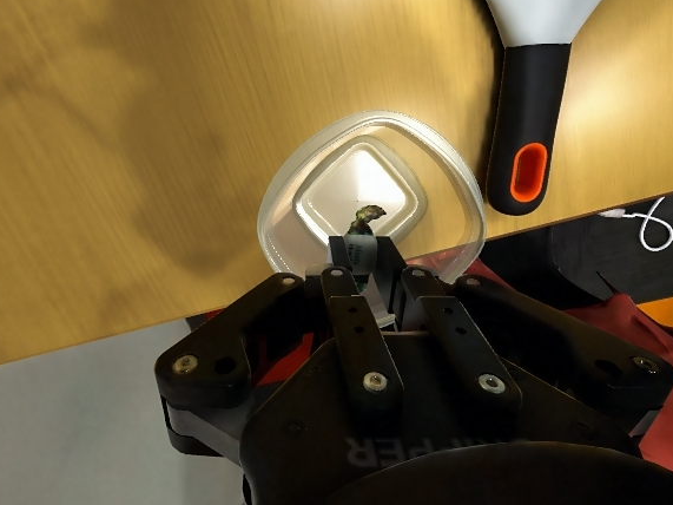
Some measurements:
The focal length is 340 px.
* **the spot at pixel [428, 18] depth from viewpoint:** 215 mm.
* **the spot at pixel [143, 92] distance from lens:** 217 mm.
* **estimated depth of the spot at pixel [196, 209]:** 253 mm.
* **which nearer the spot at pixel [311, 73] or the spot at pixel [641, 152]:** The spot at pixel [311, 73].
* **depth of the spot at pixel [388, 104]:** 233 mm.
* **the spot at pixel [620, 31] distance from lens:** 227 mm.
